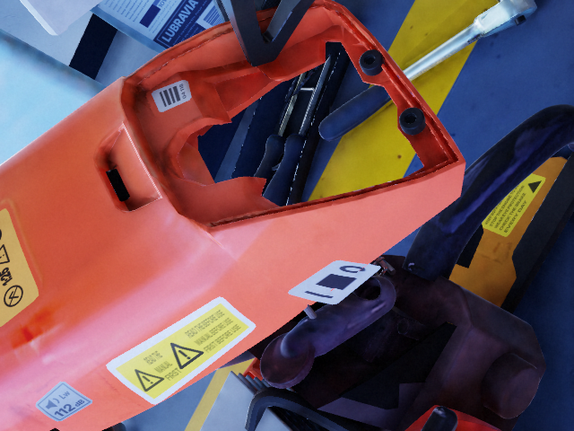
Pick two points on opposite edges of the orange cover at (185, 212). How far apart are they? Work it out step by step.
Real span ≈ 12.7 cm
Opposite edges: (113, 82), (258, 342)
Apparent span = sqrt((258 - 113)^2 + (342 - 82)^2) = 298 px
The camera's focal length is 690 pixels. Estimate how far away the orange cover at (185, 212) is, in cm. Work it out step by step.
Distance = focal length * real span / apparent span = 690 * 12.7 / 298 = 29.4 cm
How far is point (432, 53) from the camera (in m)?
0.640
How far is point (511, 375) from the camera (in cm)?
42.0
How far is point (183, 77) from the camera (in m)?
0.313
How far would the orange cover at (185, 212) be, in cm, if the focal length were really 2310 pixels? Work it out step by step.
Distance = focal length * real span / apparent span = 2310 * 12.7 / 298 = 98.4 cm
